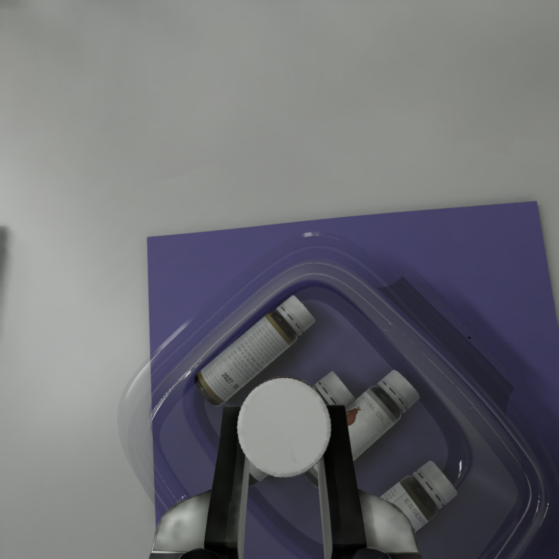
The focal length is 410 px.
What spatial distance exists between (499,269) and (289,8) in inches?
9.28

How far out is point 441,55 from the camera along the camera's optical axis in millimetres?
288

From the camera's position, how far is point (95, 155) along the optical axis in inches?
11.17

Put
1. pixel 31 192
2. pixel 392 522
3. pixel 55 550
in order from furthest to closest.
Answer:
1. pixel 31 192
2. pixel 55 550
3. pixel 392 522

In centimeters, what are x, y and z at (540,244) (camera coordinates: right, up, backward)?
(16.9, 2.3, -26.3)

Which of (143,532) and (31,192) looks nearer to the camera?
(143,532)

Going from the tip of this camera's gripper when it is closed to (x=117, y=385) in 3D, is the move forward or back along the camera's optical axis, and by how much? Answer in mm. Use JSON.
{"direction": "forward", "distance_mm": 139}

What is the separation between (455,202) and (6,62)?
0.333m

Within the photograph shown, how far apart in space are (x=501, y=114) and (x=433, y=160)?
0.191ft

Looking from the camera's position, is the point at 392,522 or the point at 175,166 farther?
the point at 175,166

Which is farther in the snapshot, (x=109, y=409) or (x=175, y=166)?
(x=175, y=166)

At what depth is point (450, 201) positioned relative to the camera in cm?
27.3

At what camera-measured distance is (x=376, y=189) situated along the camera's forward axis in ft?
0.904

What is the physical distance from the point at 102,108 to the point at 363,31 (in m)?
0.194

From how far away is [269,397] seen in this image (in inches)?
3.65

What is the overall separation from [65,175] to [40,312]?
9.5 cm

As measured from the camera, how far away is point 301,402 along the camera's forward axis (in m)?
0.092

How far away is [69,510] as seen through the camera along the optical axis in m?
0.252

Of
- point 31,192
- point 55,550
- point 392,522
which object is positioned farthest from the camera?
point 31,192

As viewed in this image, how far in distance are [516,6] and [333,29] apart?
131 millimetres

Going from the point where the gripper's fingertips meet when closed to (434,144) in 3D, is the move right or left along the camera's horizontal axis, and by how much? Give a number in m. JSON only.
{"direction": "right", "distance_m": 0.105}

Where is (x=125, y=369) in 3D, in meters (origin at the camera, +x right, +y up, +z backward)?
(-0.099, -0.058, -0.263)

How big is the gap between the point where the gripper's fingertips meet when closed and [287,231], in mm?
166

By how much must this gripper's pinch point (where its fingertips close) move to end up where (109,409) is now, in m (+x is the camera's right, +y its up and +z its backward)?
(-0.110, -0.040, -0.137)

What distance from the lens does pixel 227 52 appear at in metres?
0.292

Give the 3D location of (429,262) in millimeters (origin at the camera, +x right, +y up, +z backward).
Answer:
(97, 11, -264)

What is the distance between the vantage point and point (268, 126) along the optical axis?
11.16 inches
